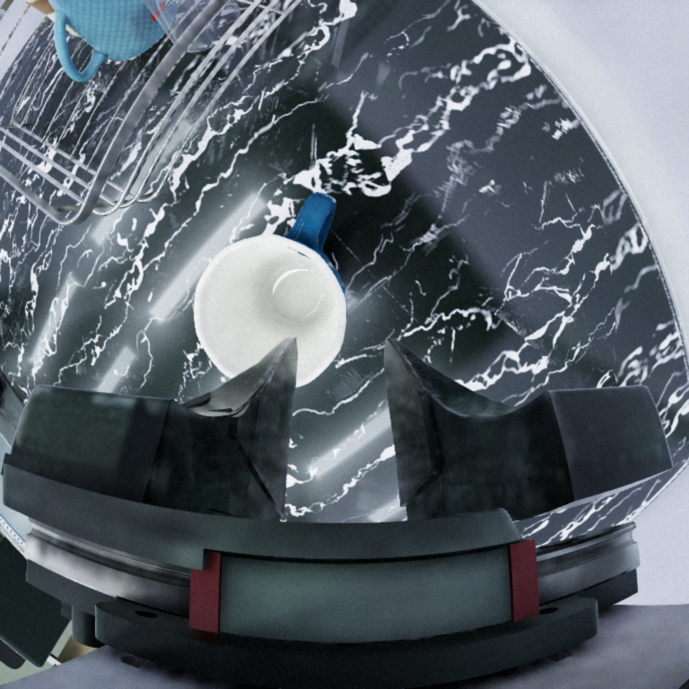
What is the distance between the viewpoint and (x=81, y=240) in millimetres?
259

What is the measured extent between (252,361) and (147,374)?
0.166 m

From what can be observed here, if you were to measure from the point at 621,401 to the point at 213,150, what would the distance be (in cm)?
30.2

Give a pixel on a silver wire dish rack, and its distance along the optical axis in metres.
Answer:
[117, 141], 0.133 metres

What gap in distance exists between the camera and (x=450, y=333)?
0.904ft

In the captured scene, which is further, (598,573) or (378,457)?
(378,457)

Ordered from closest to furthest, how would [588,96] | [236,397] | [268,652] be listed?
[268,652] < [236,397] < [588,96]

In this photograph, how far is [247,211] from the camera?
0.828ft

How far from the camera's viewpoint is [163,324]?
28.1 cm

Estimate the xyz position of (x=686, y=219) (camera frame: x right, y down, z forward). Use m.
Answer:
(0.354, -0.129, 0.205)

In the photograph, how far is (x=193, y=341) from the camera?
28.5cm

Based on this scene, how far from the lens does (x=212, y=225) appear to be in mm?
256

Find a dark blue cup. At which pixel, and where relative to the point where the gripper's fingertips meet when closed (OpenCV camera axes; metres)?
(231, 306), offset (-0.074, -0.023, 0.078)

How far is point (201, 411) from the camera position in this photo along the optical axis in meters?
0.063

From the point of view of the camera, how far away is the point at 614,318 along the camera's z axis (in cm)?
26.4

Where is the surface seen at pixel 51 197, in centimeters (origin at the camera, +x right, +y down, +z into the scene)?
(-31.6, -15.8, 24.5)

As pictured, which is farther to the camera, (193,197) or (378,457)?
(378,457)

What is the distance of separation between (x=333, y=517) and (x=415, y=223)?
0.302 meters

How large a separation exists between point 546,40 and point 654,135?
0.463ft
